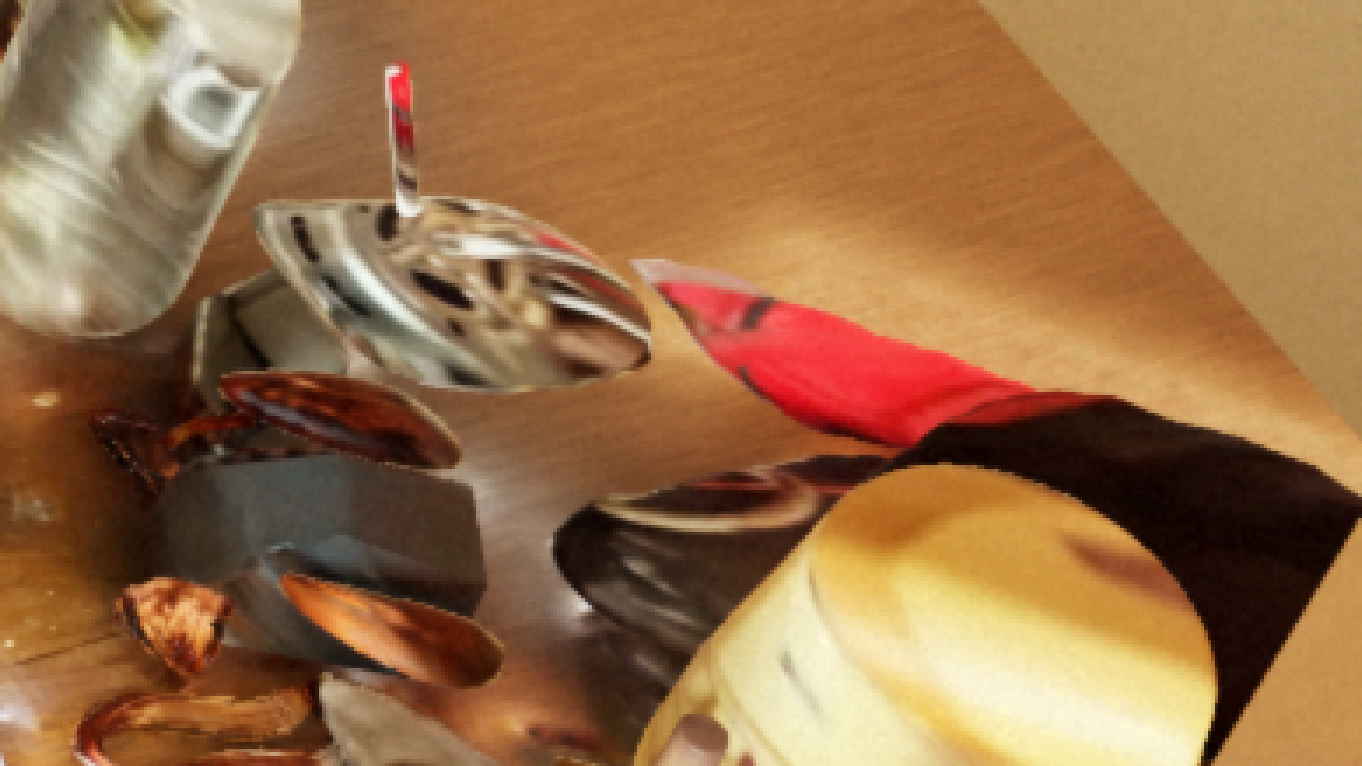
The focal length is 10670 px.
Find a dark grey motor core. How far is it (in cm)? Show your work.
Position in the image: (341, 536)
Edge pixels: (140, 529), (478, 529)
Size in pixels = 478 − 140 = 338 px
Actual size ≈ 13.9 cm
Depth = focal length × actual size ÷ size in pixels = 10670 × 13.9 ÷ 338 = 438.8 cm
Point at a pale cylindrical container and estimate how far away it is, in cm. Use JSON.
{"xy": [78, 131], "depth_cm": 437.5}
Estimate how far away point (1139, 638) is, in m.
4.287
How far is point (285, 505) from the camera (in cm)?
434.5
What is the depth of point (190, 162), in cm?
438.2
